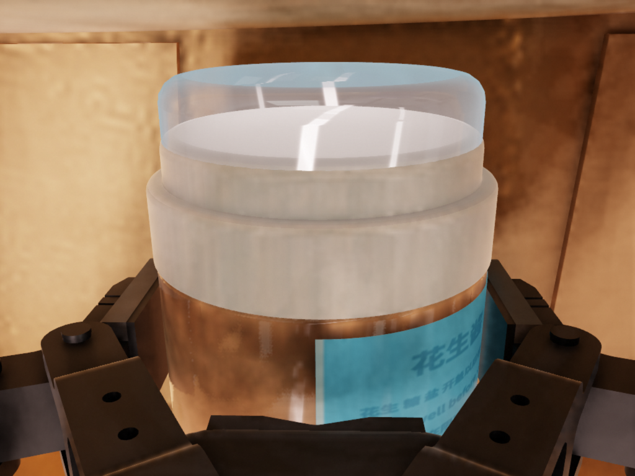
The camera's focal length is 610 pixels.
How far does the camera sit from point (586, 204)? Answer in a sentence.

Point (586, 204) sits about 17.7 centimetres away.

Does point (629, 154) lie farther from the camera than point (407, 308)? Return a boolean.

true

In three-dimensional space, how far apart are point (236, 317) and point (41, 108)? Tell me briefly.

About 10.4 centimetres apart.

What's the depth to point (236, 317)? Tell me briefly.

Depth: 10.5 centimetres.

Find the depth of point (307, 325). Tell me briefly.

About 10.2 centimetres.

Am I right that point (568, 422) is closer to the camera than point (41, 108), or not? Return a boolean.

true

